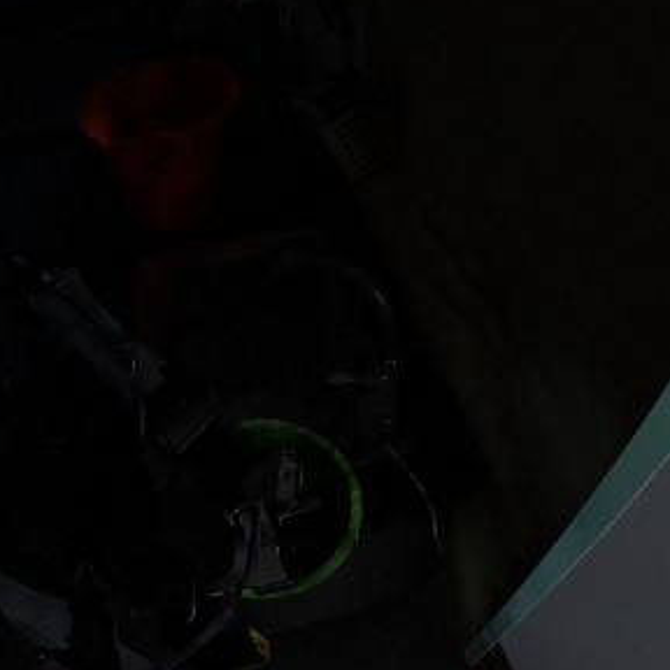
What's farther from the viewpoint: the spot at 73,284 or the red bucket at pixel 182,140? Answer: The red bucket at pixel 182,140 sits farther back.
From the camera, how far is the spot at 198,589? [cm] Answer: 45.6 centimetres.
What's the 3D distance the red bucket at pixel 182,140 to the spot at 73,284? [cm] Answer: They're about 53.2 centimetres apart.
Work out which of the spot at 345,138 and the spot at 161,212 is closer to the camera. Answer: The spot at 345,138, I think.
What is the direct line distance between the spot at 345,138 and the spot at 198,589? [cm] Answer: I get 67.2 centimetres.
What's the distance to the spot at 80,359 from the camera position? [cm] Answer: Roughly 107.4 centimetres from the viewpoint.
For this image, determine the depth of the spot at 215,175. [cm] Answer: That's 127.6 centimetres.
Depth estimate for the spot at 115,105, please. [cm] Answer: Close to 125.2 centimetres.
